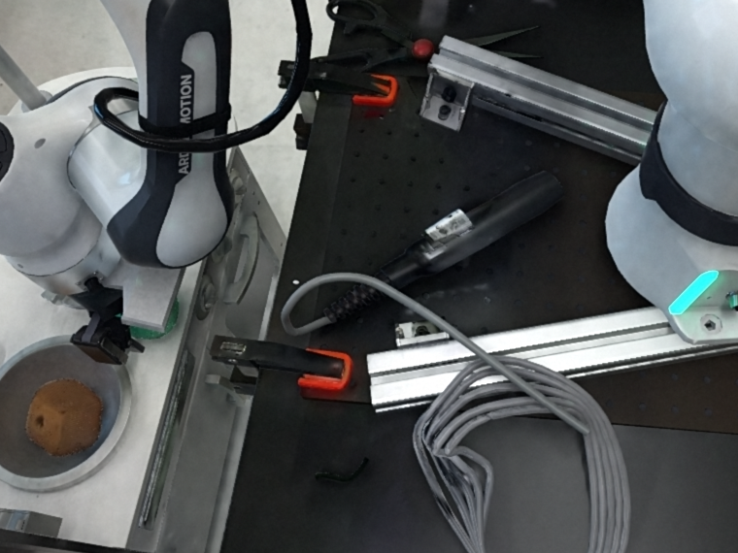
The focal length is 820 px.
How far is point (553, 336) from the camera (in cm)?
61.7
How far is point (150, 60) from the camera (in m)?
0.55
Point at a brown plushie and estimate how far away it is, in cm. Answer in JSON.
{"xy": [61, 404], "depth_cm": 88.3}
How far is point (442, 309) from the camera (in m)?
0.67
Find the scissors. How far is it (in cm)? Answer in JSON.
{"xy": [419, 51], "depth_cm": 77.7}
